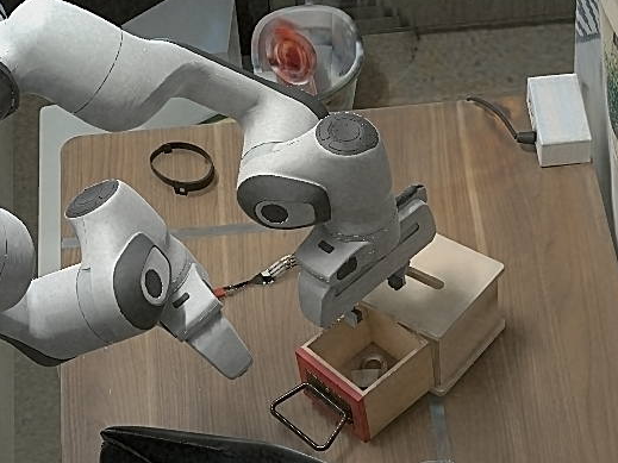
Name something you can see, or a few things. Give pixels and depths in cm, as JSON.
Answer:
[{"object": "drawer", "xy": [331, 387], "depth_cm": 291.7}, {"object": "white power outlet box", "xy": [560, 112], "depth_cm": 328.2}]

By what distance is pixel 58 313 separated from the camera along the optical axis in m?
2.600

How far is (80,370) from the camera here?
10.043 ft

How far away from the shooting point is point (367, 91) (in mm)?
4730

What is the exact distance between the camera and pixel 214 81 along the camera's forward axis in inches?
109.09

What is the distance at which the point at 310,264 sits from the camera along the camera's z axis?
9.157 ft

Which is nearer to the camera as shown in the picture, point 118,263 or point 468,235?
point 118,263

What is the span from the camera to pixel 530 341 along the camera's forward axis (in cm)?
304.6

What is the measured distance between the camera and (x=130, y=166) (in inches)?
131.11

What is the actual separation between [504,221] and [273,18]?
4.809 feet

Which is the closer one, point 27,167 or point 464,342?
point 464,342

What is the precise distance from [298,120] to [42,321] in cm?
40.1

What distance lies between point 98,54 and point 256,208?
269 millimetres

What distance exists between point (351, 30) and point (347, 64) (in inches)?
3.53

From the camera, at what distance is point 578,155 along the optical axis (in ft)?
10.693

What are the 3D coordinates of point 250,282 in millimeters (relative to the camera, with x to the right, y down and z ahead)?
(-77, 68, 3146)

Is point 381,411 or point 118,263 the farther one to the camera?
point 381,411

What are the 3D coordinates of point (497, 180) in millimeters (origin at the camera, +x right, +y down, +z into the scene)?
(258, -70, 3262)
